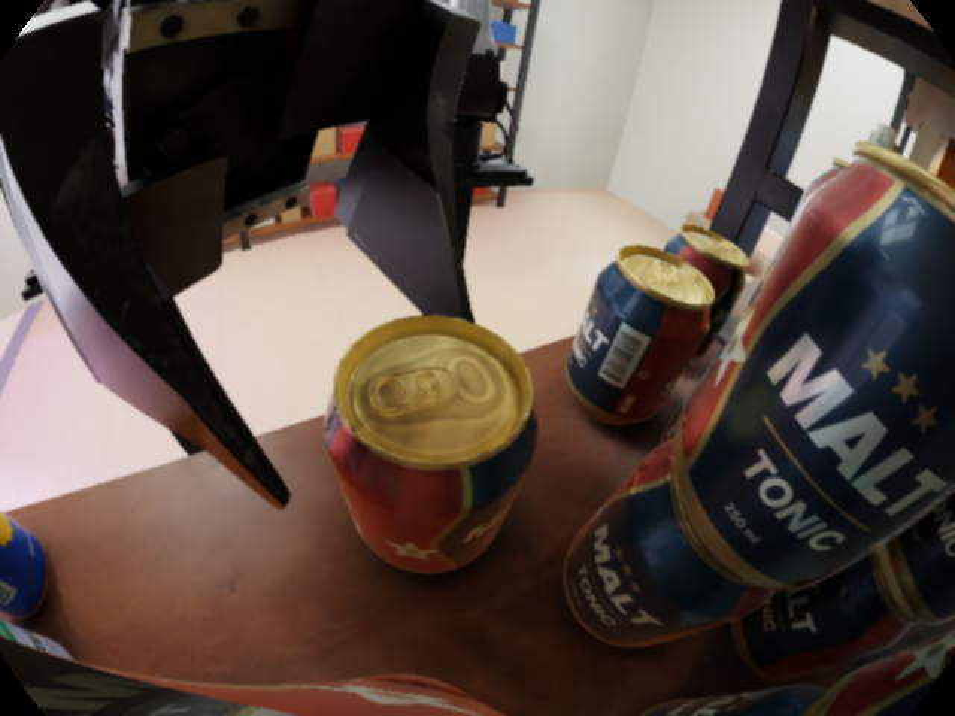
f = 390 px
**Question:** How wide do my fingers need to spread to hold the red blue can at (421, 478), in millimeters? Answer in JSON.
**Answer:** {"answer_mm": 58}

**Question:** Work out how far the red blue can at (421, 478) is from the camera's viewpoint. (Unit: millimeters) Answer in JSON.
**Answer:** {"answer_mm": 88}

